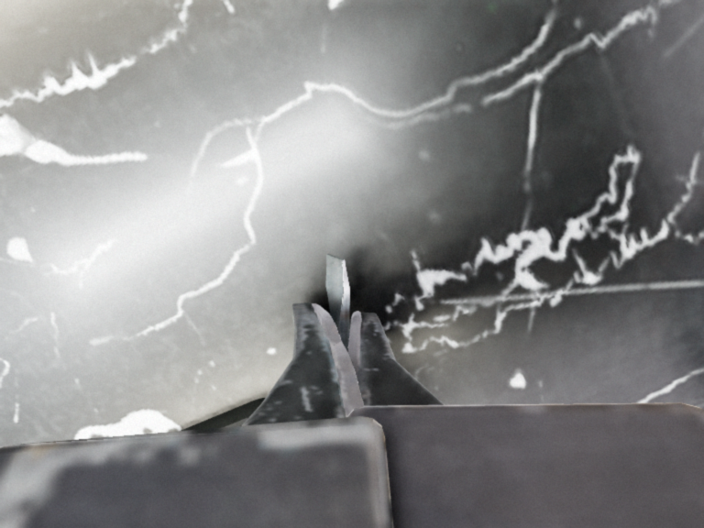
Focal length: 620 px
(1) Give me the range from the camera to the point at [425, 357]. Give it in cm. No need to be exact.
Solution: 16 cm
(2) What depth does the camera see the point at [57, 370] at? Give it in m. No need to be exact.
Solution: 0.16 m
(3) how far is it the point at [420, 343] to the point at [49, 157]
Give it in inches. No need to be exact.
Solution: 4 in
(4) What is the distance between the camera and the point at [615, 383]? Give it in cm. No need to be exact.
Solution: 16 cm
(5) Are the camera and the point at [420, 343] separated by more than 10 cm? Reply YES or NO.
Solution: YES
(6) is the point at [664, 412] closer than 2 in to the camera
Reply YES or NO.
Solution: YES
